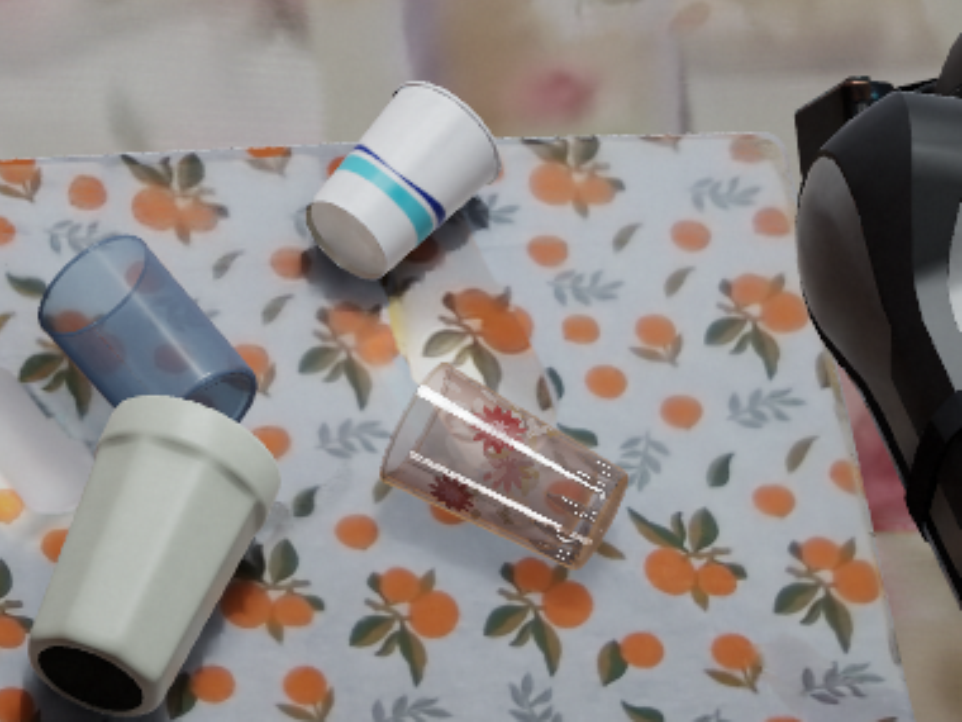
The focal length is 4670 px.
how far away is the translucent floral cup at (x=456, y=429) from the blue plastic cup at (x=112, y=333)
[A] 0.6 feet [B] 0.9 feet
A
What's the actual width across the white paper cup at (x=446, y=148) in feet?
0.2 feet
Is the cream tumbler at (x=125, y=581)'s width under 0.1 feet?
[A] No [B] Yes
A
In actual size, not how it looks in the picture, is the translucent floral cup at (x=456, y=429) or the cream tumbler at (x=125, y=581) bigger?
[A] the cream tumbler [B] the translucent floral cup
A
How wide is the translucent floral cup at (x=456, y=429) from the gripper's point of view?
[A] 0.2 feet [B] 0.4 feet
A
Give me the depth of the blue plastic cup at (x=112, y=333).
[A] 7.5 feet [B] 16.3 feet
A
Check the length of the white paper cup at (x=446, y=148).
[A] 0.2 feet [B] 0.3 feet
B
